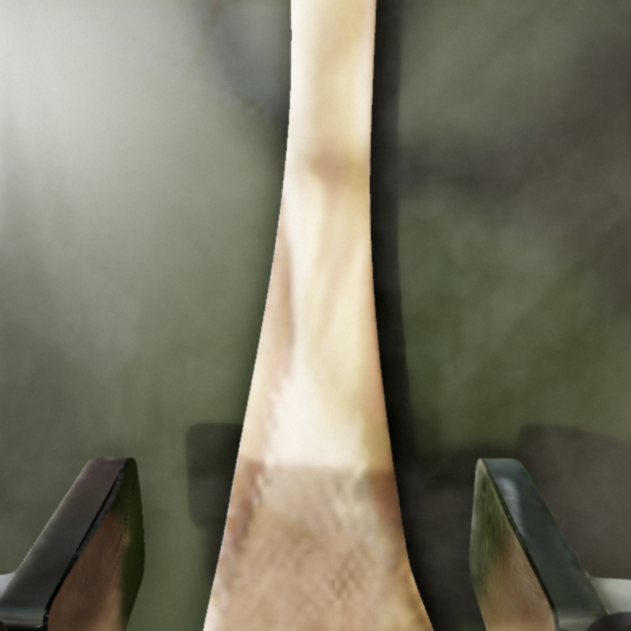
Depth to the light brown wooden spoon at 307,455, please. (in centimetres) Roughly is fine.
About 12 cm.
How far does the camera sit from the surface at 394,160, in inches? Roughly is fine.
About 5 in.
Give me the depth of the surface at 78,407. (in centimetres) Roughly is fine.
About 13 cm.
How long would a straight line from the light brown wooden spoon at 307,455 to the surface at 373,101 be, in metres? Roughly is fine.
About 0.06 m.
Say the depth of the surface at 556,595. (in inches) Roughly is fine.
About 3 in.
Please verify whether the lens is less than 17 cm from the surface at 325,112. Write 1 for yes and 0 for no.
1
